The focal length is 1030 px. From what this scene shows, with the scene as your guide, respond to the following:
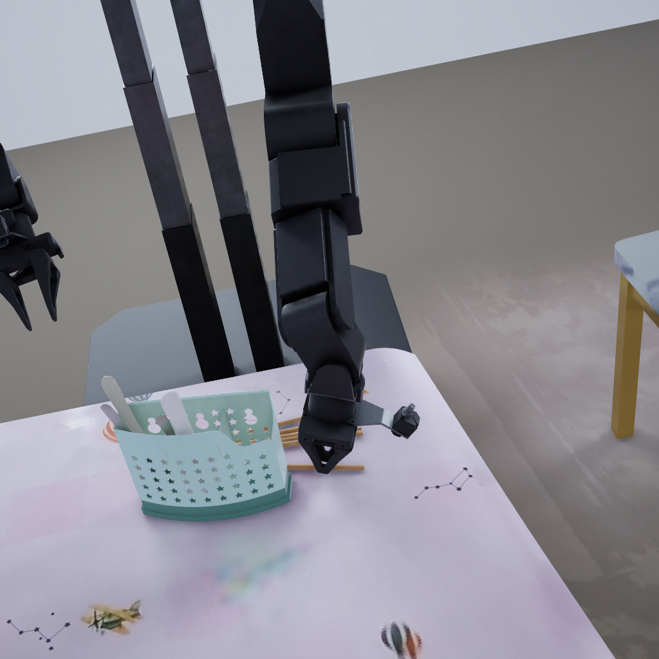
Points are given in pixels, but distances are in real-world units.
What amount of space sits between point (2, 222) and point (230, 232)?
19.25 inches

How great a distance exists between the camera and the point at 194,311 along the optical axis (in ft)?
5.699

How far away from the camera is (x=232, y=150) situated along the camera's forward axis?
5.189 feet

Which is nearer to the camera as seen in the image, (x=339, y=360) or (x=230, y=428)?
(x=339, y=360)

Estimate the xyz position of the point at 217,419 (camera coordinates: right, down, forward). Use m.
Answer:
(-0.136, 0.110, 1.260)

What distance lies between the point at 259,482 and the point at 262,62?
51.8cm

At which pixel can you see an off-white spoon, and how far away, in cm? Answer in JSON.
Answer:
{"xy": [121, 408], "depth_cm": 123.5}

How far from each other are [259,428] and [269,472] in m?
0.057

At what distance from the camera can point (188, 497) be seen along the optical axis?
1.256 m

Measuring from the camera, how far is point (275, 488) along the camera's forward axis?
49.76 inches

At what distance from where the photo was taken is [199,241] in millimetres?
1705

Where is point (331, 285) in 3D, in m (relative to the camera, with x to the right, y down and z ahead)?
(0.003, -0.049, 1.151)

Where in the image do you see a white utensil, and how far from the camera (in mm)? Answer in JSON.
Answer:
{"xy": [179, 416], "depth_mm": 1179}

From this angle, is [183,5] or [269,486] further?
[183,5]

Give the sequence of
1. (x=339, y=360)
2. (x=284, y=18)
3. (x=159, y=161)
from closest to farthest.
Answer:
(x=339, y=360)
(x=284, y=18)
(x=159, y=161)

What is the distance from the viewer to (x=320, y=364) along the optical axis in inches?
46.08

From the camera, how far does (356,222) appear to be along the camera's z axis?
4.061 feet

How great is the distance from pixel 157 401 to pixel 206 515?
0.155 meters

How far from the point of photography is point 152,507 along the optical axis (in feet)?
4.230
